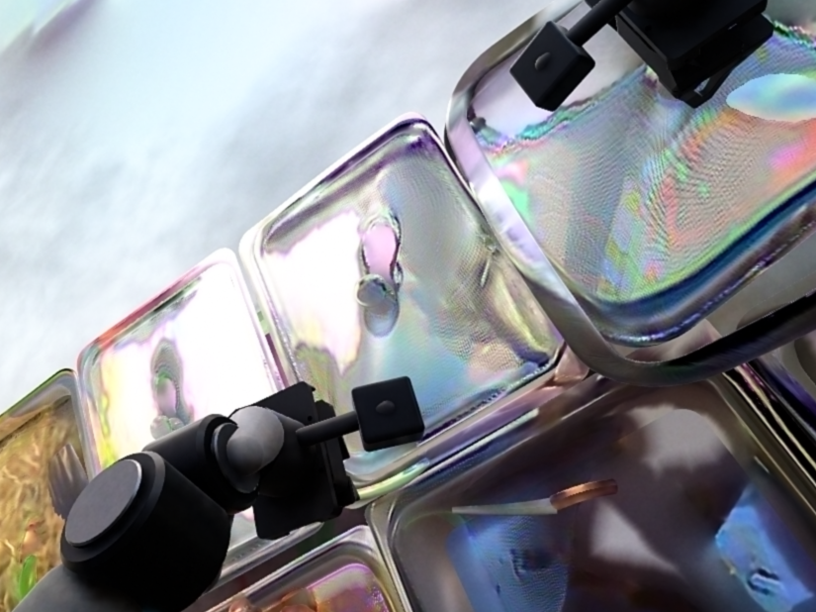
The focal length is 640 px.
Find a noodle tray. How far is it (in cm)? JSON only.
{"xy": [61, 383], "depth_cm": 82.9}
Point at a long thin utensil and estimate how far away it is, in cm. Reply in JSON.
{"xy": [584, 491], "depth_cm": 53.8}
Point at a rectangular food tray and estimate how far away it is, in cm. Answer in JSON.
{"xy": [226, 259], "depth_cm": 75.8}
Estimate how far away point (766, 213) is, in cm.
45.4
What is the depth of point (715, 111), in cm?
49.2
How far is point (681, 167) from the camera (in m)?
0.490
